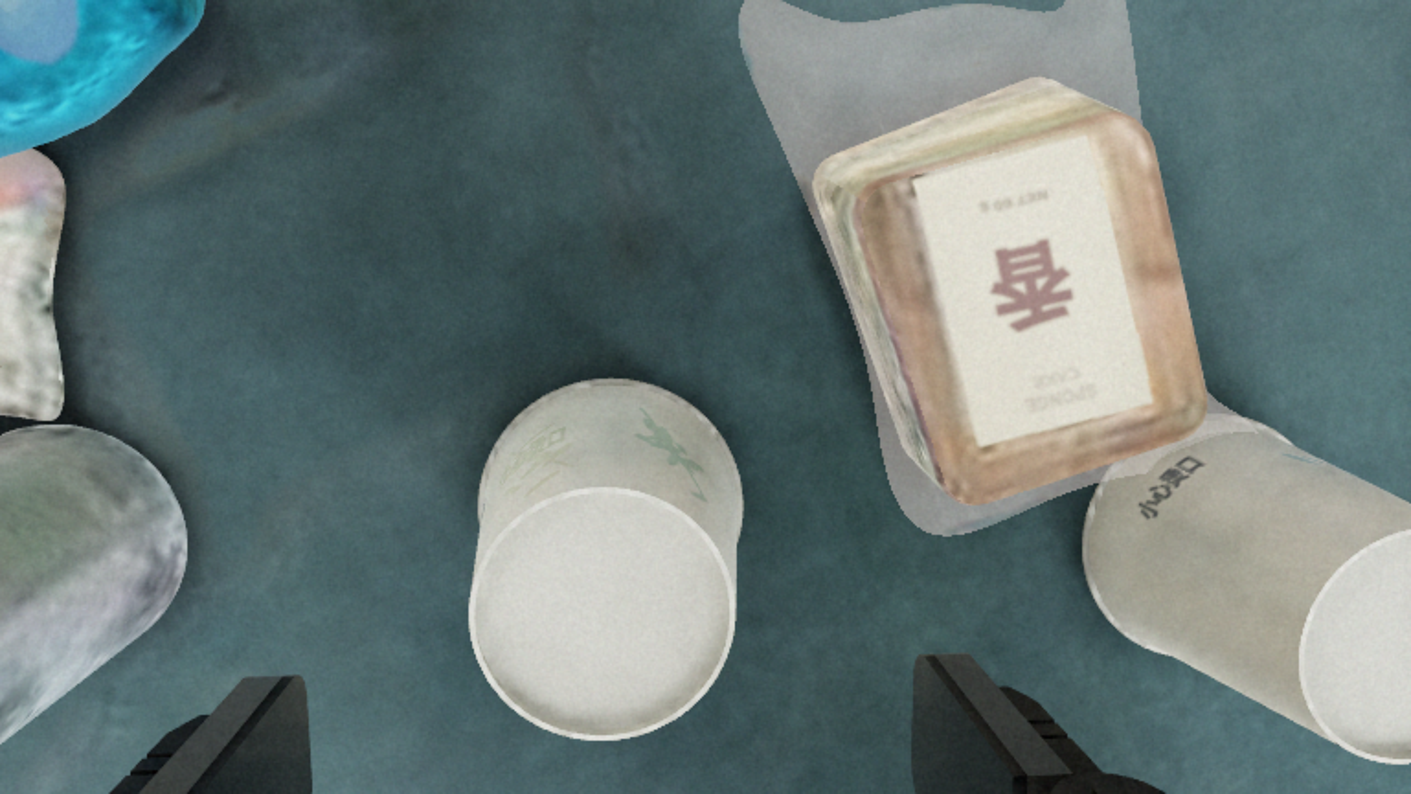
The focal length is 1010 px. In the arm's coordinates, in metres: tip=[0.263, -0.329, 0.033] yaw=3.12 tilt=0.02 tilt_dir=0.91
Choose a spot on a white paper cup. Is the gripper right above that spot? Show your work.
White paper cup: pixel (654, 623)
Spot straight below the gripper: (622, 586)
Error right in the picture ≈ 0.006 m
Error up in the picture ≈ -0.008 m
Picture right, in the arm's axes = (cos(yaw), sin(yaw)) = (cos(3.12), sin(3.12)) = (-1.000, 0.022)
Picture up, in the arm's axes = (-sin(yaw), cos(yaw)) = (-0.022, -1.000)
Move = error right × picture right + error up × picture up = 0.006 × (-1.000, 0.022) + (-0.008) × (-0.022, -1.000) = (-0.006, 0.008) m
Goal = tip + move = (0.263, -0.329) + (-0.006, 0.008) = (0.257, -0.321) m
Distance to move = √((-0.006)² + 0.008²) = 0.010 m
Lined up (within 0.02 m)? 0.010 < 0.02, so yes
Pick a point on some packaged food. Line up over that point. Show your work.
Packaged food: pixel (1055, 263)
Spot straight below the gripper: (622, 586)
Error right in the picture ≈ 0.104 m
Error up in the picture ≈ 0.062 m
Picture right, in the arm's axes = (cos(yaw), sin(yaw)) = (cos(3.12), sin(3.12)) = (-1.000, 0.022)
Picture up, in the arm's axes = (-sin(yaw), cos(yaw)) = (-0.022, -1.000)
Move = error right × picture right + error up × picture up = 0.104 × (-1.000, 0.022) + 0.062 × (-0.022, -1.000) = (-0.105, -0.060) m
Goal = tip + move = (0.263, -0.329) + (-0.105, -0.060) = (0.158, -0.389) m
Distance to move = √((-0.105)² + (-0.060)²) = 0.121 m
Already lined up (within 0.02 m)? 0.121 ≥ 0.02, so no
